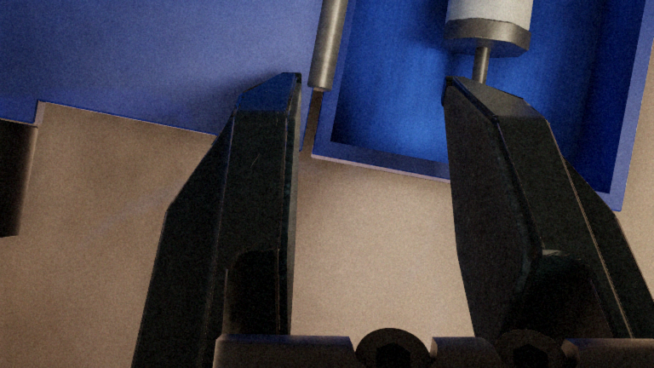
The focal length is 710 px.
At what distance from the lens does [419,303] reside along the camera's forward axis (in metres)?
0.163

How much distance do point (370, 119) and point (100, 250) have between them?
6.7 centimetres

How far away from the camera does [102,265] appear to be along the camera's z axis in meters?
0.160

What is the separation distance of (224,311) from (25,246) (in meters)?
0.103

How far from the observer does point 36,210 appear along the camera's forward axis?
0.159m

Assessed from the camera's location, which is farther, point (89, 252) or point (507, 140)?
point (89, 252)

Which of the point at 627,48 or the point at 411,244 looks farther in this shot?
the point at 411,244

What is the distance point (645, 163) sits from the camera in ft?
0.539

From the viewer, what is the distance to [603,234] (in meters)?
0.091

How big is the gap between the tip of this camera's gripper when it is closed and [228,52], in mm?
26

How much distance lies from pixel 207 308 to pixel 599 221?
0.171ft

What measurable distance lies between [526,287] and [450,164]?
4.0 cm

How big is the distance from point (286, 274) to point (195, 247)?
1.2cm

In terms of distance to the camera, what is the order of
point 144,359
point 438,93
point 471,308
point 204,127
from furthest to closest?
1. point 438,93
2. point 204,127
3. point 471,308
4. point 144,359

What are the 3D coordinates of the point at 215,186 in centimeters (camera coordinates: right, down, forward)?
(-1.5, 0.0, 9.5)

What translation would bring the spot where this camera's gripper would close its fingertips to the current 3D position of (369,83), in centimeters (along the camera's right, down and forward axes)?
(0.1, -0.4, 2.7)

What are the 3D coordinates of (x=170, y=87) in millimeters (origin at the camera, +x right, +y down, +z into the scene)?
(-27, -17, 124)

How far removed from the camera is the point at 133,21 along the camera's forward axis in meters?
0.122

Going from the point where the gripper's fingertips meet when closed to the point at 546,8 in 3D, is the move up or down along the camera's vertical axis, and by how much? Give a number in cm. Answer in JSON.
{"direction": "up", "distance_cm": 2.1}

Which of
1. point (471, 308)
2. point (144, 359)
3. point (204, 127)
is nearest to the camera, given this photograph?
point (144, 359)

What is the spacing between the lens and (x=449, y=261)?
0.534 feet

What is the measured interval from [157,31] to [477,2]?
0.202 feet

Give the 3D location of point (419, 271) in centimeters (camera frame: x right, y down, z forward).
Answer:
(2.1, 2.0, 16.3)

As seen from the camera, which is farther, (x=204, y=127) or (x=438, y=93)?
(x=438, y=93)

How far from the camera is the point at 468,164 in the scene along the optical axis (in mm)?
108

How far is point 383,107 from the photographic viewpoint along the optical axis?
15.5cm

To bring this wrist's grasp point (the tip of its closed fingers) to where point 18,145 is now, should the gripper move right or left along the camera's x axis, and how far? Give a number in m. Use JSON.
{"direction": "left", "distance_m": 0.060}
